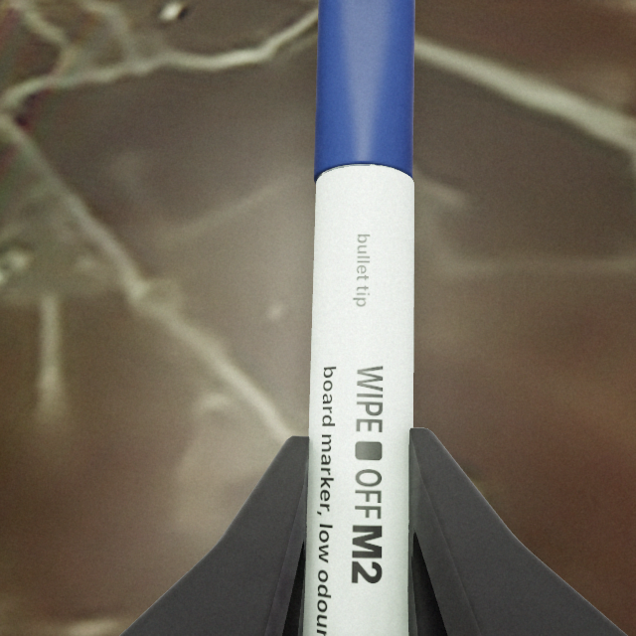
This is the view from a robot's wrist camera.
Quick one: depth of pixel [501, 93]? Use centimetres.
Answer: It's roughly 17.6cm from the lens.
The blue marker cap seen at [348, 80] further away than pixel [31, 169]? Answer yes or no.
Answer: No.
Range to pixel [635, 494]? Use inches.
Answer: 5.8in from the camera.
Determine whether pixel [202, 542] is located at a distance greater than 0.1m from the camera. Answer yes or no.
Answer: Yes.
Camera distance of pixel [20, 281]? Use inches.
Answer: Looks like 6.4in.
